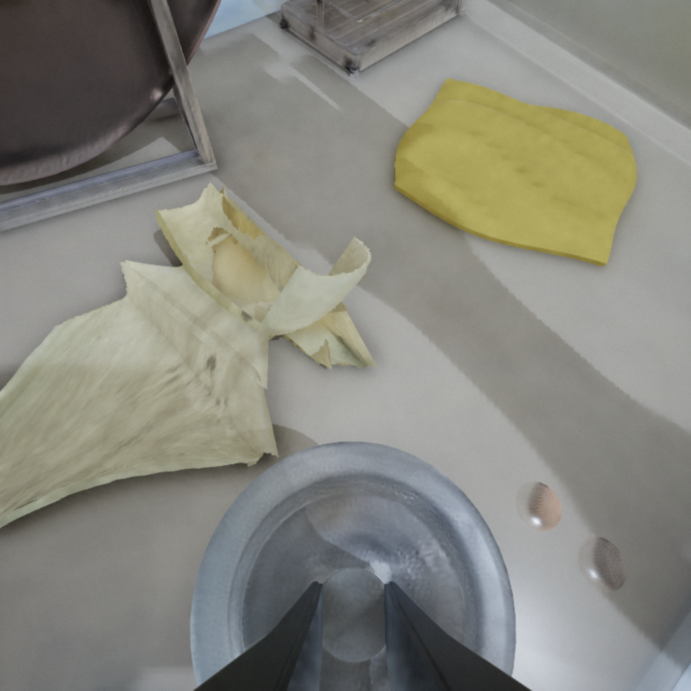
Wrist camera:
From this vantage point, how far off is pixel (x=480, y=198)? A rough figure will do.
0.27 meters
Depth of the yellow cleaning cloth @ (x=561, y=202) from the viewer? A rough figure will do.
0.27 meters
Is the pale yellow towel @ (x=166, y=337) nearer than 0.3 meters to the camera or not? Return a boolean.
true
Distance from camera to pixel (x=217, y=427): does it exceed 0.3 meters? Return a boolean.
false
Could you estimate how far pixel (x=175, y=397) is from the camera? A rough figure will do.
0.21 meters
